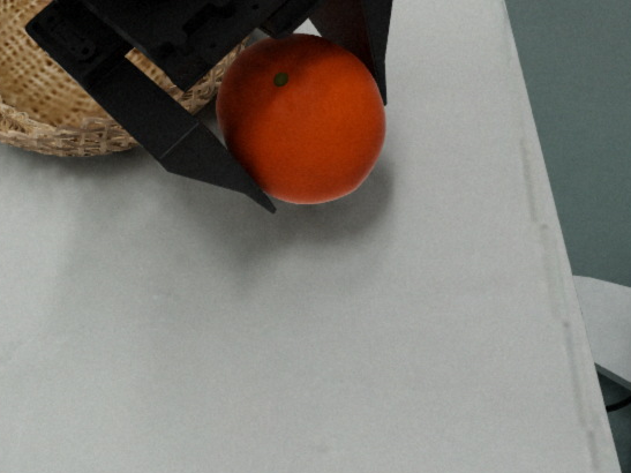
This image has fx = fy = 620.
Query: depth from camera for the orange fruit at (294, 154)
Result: 25.0 centimeters
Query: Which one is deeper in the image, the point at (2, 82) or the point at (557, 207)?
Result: the point at (557, 207)
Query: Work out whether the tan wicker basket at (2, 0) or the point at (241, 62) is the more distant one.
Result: the tan wicker basket at (2, 0)
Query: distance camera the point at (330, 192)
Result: 26.5 centimeters
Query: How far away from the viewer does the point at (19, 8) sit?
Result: 46.2 centimeters
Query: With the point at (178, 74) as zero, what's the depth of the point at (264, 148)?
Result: 4.2 centimeters
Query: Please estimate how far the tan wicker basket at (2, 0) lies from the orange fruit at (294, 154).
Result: 35.0 centimeters
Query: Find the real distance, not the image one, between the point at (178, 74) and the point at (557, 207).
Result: 100.0 centimeters
